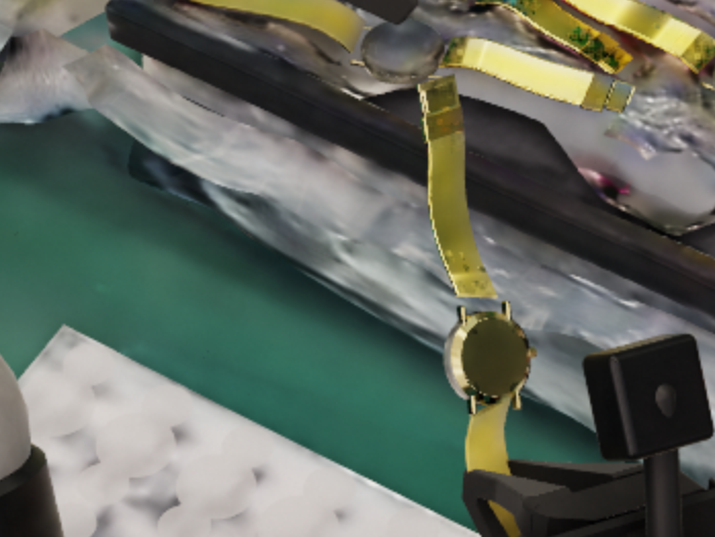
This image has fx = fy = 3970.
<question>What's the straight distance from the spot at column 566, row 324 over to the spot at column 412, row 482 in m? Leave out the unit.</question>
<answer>0.12</answer>
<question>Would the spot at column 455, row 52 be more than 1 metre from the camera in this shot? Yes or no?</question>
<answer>Yes.</answer>
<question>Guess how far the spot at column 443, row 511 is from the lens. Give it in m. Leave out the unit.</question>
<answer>1.83</answer>
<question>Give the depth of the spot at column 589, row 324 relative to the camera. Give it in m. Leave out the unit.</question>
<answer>1.78</answer>
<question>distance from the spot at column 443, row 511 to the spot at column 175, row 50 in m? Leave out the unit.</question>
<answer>0.25</answer>
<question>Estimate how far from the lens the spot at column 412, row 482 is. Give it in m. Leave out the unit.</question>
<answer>1.84</answer>
